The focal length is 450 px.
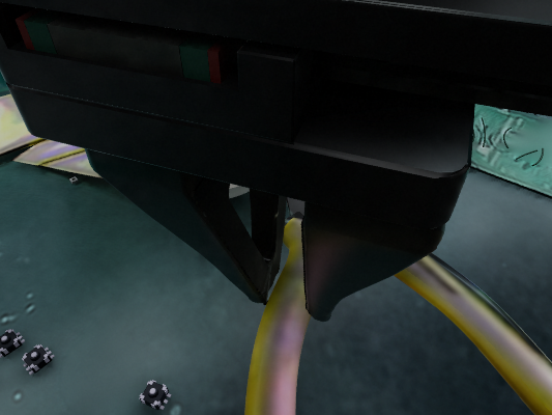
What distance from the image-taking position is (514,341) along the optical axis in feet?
0.39

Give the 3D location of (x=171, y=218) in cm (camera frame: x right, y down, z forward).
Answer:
(-2.0, 0.2, 8.6)

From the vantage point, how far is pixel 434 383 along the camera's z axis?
0.570 ft

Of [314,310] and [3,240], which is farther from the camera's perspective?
[3,240]

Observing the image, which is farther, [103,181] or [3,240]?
[103,181]

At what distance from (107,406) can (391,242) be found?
0.15 metres

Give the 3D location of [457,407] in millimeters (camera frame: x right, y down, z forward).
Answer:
(67, 74, 167)

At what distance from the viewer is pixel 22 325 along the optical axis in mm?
192

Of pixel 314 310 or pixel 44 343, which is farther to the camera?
pixel 44 343

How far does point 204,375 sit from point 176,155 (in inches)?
5.31

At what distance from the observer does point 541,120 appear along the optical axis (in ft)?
0.97

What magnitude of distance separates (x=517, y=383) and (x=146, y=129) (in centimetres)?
11.0

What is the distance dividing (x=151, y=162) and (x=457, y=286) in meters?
0.10

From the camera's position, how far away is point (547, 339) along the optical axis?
7.35 inches

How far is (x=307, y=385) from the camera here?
0.17 m

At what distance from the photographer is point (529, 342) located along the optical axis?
0.12m

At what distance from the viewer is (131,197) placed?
0.08 meters
